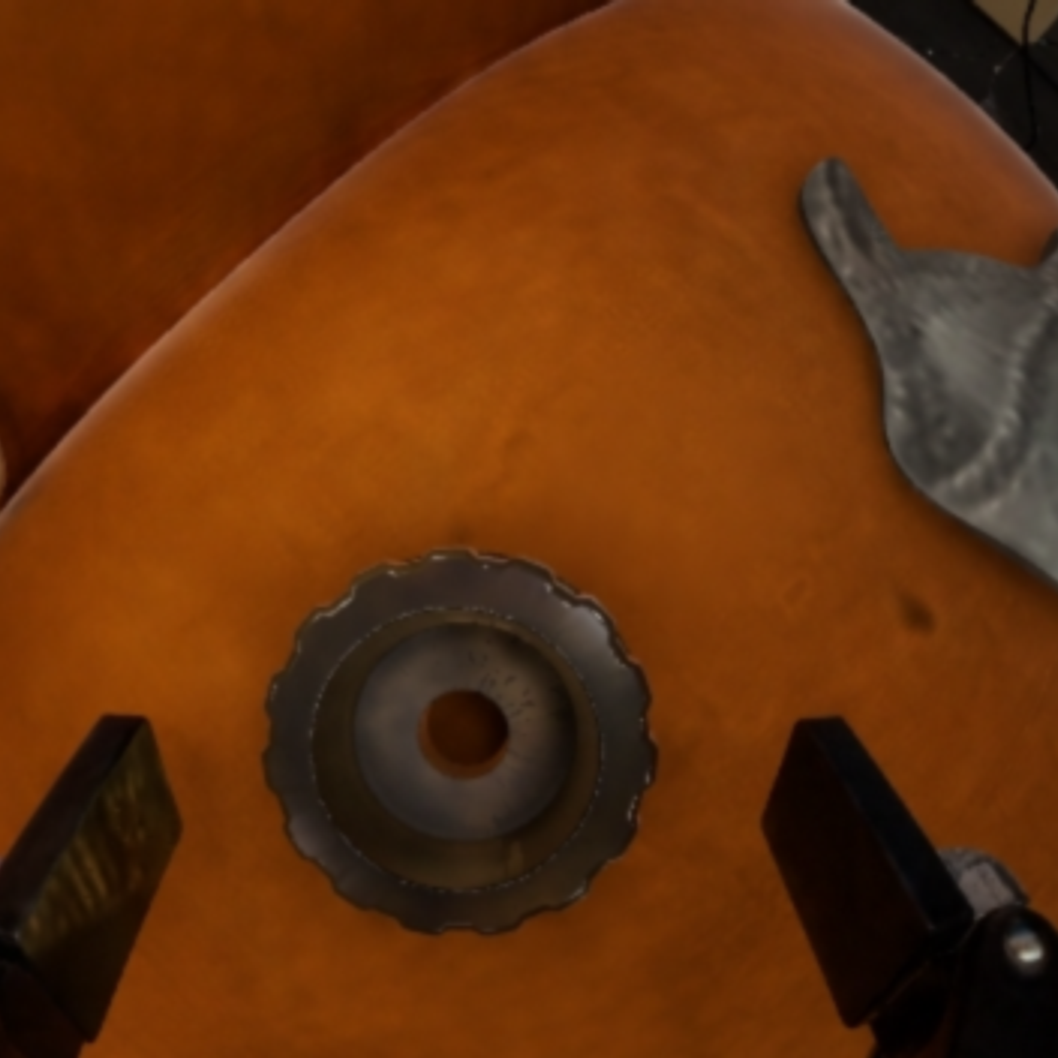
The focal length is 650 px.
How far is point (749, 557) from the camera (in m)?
0.119
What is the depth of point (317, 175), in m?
0.168
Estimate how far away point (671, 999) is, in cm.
11.2
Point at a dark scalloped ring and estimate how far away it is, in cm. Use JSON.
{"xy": [332, 716], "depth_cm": 9.6}
